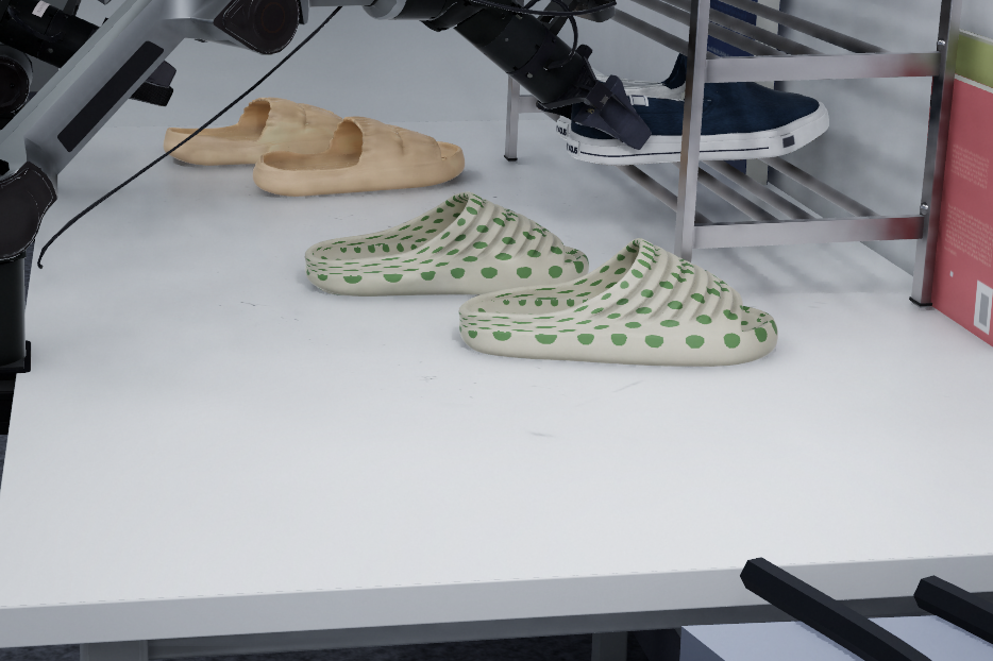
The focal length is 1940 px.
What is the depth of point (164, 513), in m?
1.208
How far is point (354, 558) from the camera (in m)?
1.144
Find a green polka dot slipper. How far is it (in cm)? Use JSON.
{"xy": [671, 297], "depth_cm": 150.8}
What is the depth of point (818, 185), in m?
1.799
